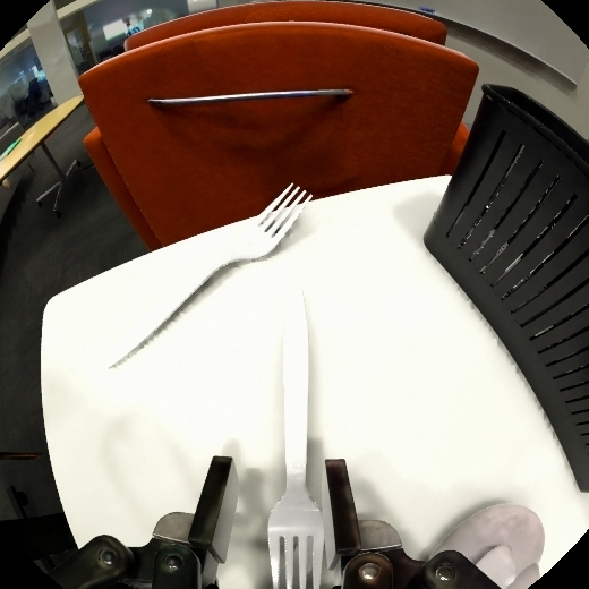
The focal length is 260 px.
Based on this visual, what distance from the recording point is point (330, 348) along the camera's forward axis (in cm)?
13.0

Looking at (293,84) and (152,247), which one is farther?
(152,247)

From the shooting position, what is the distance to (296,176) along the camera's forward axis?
44.8cm

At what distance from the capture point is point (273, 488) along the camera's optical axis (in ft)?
0.321

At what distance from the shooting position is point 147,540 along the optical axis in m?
0.078

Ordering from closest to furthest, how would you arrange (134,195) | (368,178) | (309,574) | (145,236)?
(309,574) → (368,178) → (134,195) → (145,236)

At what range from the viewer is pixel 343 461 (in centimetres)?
7.6

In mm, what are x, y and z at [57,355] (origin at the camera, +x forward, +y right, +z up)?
(125, -164, -43)

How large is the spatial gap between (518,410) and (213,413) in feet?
0.573

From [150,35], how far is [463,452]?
0.737 m

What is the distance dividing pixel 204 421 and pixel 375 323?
102 mm

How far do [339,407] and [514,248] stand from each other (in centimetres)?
11.7

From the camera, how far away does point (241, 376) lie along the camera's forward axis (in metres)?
0.124

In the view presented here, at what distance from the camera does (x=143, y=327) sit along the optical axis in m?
0.130

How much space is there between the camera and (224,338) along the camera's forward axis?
13.3 centimetres

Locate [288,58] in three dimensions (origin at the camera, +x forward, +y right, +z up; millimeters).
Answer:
(254, -9, 322)

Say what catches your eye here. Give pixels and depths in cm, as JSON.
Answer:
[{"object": "black cutlery box", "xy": [575, 222], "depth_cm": 5.7}, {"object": "fork", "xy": [286, 523], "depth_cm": 8.6}]

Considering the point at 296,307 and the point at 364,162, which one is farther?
the point at 364,162
